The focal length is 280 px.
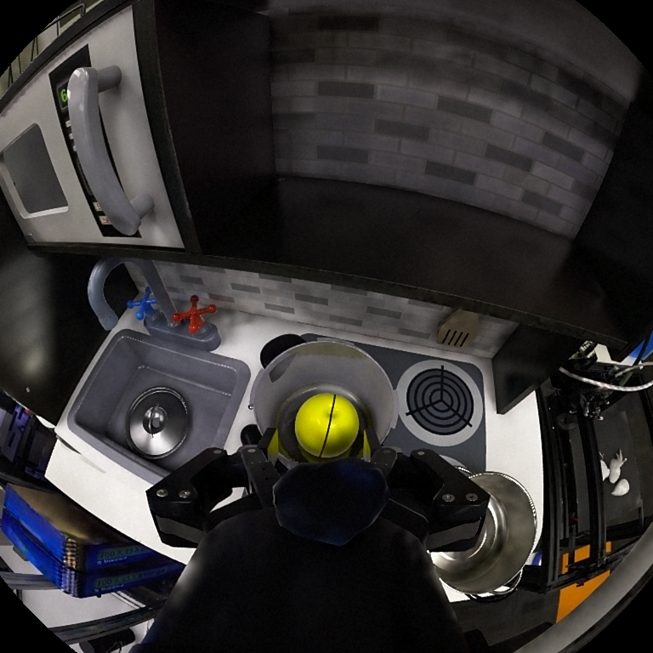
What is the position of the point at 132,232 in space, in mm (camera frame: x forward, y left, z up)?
(124, 107, 52)

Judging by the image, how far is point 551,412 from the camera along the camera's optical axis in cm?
34.7

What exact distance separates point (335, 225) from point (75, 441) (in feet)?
1.38

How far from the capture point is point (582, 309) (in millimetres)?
134

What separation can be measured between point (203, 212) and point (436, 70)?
189mm

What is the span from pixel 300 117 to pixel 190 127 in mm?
114

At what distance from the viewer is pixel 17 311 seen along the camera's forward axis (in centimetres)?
19.3

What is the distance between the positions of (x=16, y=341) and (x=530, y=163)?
0.57 m

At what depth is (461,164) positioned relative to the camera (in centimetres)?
18.4

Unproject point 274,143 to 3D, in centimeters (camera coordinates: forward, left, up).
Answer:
(20.5, 4.5, 15.7)

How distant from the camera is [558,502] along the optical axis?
9.76 inches

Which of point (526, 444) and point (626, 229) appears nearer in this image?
point (626, 229)

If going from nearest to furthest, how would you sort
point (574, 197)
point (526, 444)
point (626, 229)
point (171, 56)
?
point (171, 56) < point (626, 229) < point (574, 197) < point (526, 444)

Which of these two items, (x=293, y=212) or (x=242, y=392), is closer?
(x=293, y=212)

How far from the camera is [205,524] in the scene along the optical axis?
0.08m

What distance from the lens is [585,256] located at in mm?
175

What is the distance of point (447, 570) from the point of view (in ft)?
0.63
